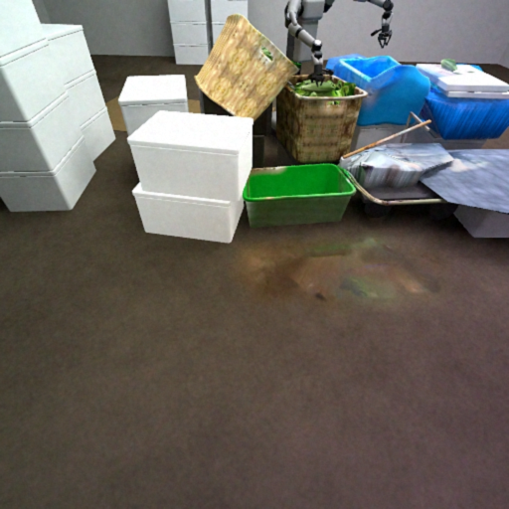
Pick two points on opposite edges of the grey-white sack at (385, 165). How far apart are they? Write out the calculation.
Physical size ≈ 64.5 cm
Opposite edges: (342, 167), (445, 164)
Size in the image = √((445 - 342)² + (167 - 164)²) = 103 px
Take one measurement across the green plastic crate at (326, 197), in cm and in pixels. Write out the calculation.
Physical size ≈ 69.7 cm
Opposite edges: (242, 198), (355, 190)
Size in the image = √((355 - 242)² + (198 - 190)²) = 113 px
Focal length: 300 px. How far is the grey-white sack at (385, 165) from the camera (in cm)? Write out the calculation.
Depth = focal length · physical size / size in the image = 300 · 64.5 / 103 = 187.9 cm
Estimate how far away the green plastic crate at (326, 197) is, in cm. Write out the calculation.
Depth = focal length · physical size / size in the image = 300 · 69.7 / 113 = 185.0 cm
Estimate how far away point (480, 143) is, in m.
2.300
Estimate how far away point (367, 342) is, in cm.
137.2
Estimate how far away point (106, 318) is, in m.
1.440
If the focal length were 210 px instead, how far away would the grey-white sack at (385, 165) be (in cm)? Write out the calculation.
Depth = focal length · physical size / size in the image = 210 · 64.5 / 103 = 131.5 cm
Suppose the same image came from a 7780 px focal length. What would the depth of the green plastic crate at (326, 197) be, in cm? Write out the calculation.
Depth = focal length · physical size / size in the image = 7780 · 69.7 / 113 = 4798.8 cm
